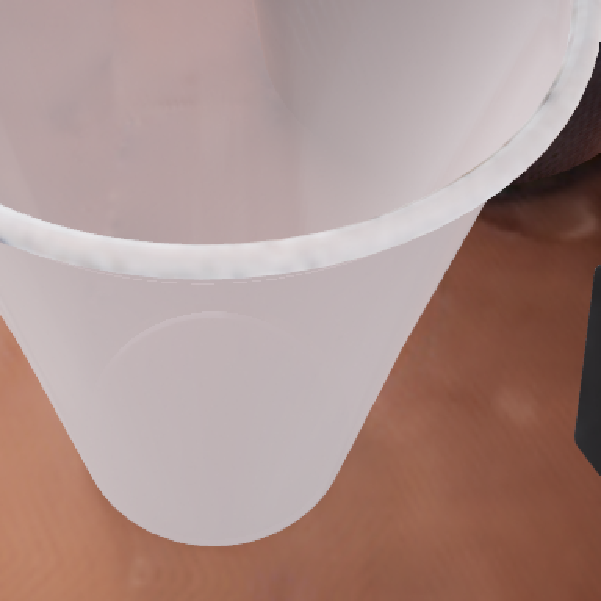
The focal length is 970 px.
am i left of the spot at pixel (x=586, y=129)
Answer: Yep
Along the gripper's pointing direction, would the spot at pixel (x=548, y=166) lie beyond a 3 in advance?
Answer: Yep
Which one, up or down in the camera frame, makes the tool point straight at the spot at pixel (x=586, y=129)?
Answer: Up
Current distance from fingertips to the spot at pixel (x=576, y=152)?
Answer: About 4.8 in
What planar move lines the claw up with the spot at pixel (x=548, y=166), no forward motion?
Answer: 2.6 in right; 0.1 in up
Checking: how far is the spot at pixel (x=586, y=129) from my camera right now?
Answer: About 7.6 in
